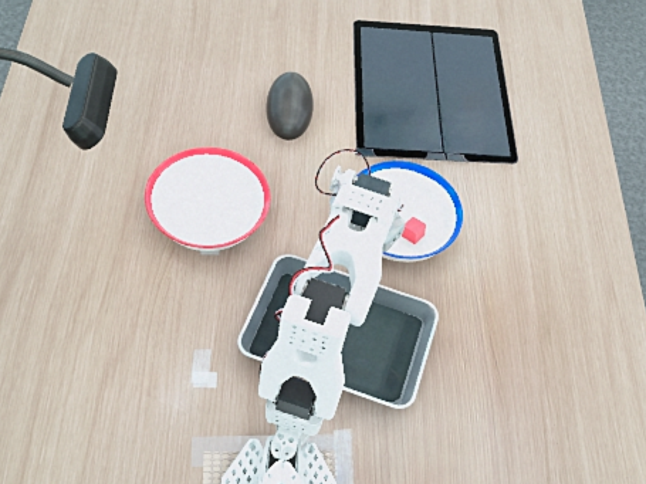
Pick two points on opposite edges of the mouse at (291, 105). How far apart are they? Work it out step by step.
Actual size: about 6.1 cm
Opposite edges: (265, 105), (313, 105)
Size in pixels = 313 - 265 = 48 px
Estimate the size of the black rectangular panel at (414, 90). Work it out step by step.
Actual size: about 21.3 cm
Opposite edges: (355, 88), (507, 95)
Size in pixels = sqrt((507 - 355)^2 + (95 - 88)^2) = 152 px
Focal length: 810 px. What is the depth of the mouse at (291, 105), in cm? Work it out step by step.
Distance = focal length * actual size / size in pixels = 810 * 6.1 / 48 = 102.9 cm
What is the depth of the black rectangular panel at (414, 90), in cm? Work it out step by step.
Distance = focal length * actual size / size in pixels = 810 * 21.3 / 152 = 113.5 cm
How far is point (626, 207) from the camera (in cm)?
201.8
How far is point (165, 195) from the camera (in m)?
0.95
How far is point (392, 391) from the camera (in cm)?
86.2
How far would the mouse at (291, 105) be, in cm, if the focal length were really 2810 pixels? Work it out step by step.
Distance = focal length * actual size / size in pixels = 2810 * 6.1 / 48 = 357.1 cm
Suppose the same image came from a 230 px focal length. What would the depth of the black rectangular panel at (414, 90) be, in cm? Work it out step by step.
Distance = focal length * actual size / size in pixels = 230 * 21.3 / 152 = 32.2 cm
